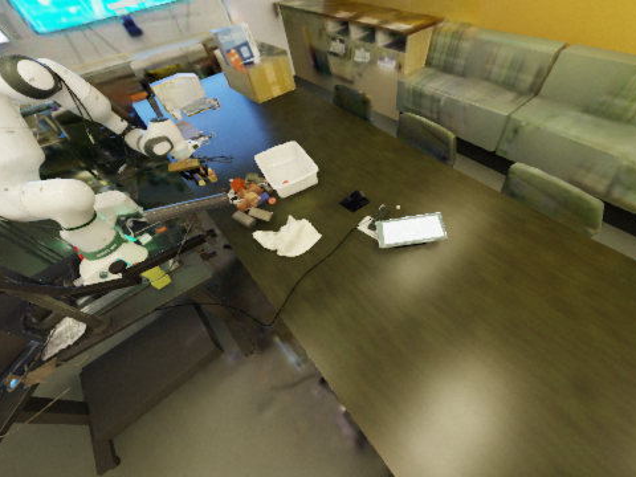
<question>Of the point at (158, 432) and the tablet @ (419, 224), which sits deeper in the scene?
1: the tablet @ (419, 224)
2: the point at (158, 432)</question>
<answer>2</answer>
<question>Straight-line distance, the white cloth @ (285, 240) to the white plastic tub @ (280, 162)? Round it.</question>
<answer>2 ft</answer>
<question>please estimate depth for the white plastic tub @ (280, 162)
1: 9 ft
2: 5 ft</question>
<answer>2</answer>
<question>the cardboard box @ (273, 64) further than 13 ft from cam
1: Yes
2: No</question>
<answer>2</answer>
